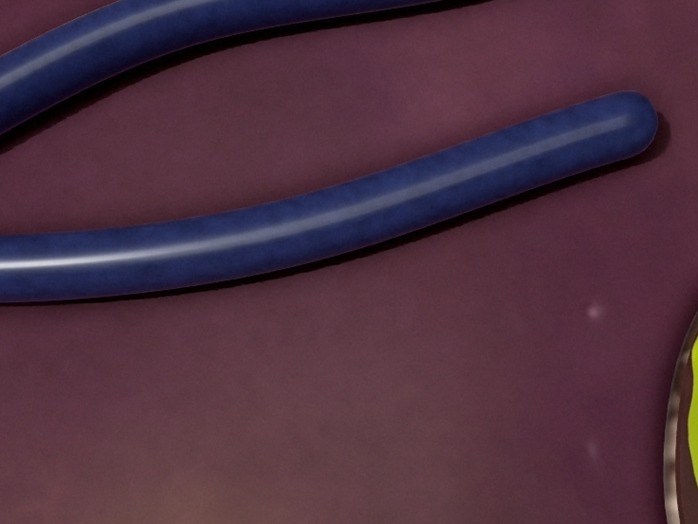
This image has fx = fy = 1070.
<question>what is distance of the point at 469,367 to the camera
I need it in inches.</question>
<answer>Approximately 6.8 in.</answer>
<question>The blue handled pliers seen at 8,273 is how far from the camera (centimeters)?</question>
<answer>The camera is 16.8 cm from the blue handled pliers seen at 8,273.</answer>
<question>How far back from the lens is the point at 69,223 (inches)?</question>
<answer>That's 7.3 in.</answer>
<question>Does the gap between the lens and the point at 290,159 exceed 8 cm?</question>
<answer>Yep.</answer>
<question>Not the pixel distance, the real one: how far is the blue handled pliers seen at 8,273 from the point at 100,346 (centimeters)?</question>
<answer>approx 2.0 cm</answer>
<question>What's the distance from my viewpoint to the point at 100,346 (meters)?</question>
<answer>Maybe 0.179 m.</answer>
